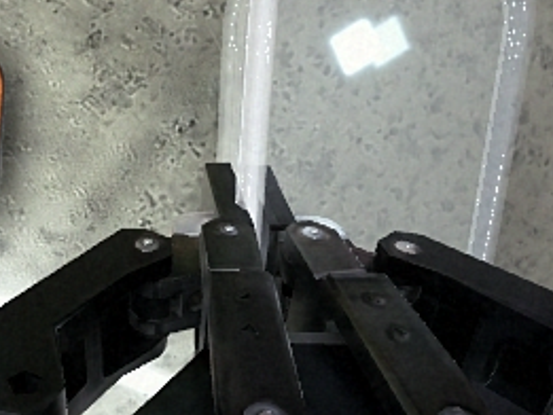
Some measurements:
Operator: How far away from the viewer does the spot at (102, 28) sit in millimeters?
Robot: 191
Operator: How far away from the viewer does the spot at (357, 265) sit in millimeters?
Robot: 123
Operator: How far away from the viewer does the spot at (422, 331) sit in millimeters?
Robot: 101
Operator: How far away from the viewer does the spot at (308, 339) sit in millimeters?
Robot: 106
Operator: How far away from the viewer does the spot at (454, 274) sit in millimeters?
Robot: 126
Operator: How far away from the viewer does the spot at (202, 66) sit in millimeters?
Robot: 207
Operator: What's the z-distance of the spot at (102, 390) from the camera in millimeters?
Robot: 113
